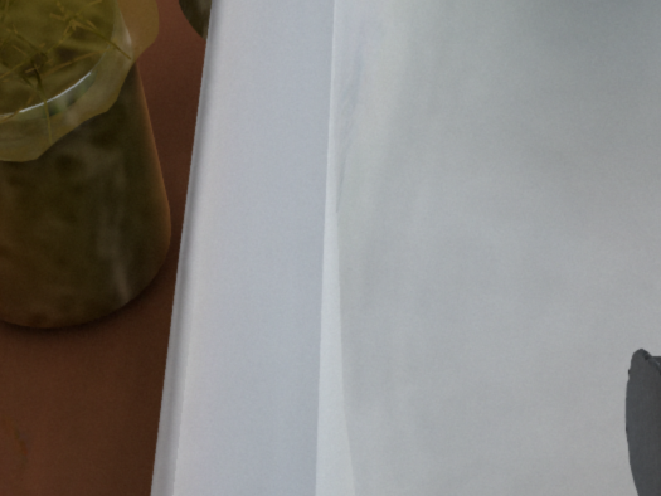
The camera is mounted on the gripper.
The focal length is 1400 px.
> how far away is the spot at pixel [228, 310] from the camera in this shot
Looking through the camera, the spot at pixel [228, 310] is about 14.6cm away.
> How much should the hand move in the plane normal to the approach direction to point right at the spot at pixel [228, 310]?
In the gripper's own frame, pointing the fingers straight at the spot at pixel [228, 310] calls for a shift of 0.3cm to the left and 1.2cm down.
